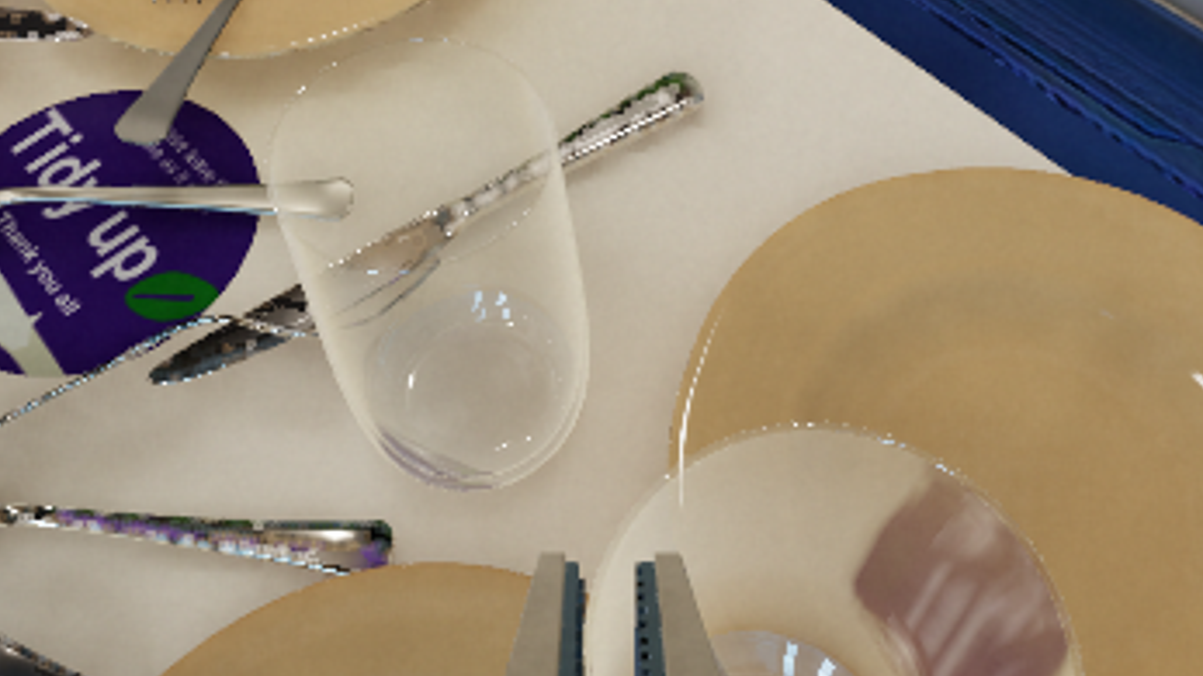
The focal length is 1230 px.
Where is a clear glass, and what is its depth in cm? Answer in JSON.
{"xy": [362, 202], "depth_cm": 36.1}
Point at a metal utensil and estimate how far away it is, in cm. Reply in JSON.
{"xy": [317, 546], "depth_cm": 38.2}
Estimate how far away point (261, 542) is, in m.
0.380
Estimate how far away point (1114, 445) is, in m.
0.393
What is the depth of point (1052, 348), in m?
0.413
